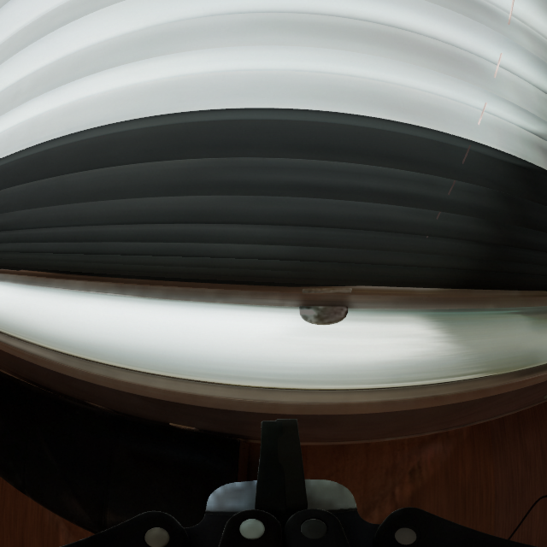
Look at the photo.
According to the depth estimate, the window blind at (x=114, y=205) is 5 inches from the camera.
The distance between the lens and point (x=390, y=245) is 6 inches.
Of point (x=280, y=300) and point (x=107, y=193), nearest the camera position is point (x=107, y=193).
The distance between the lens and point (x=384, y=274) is 6 inches.
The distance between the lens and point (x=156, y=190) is 5 inches.
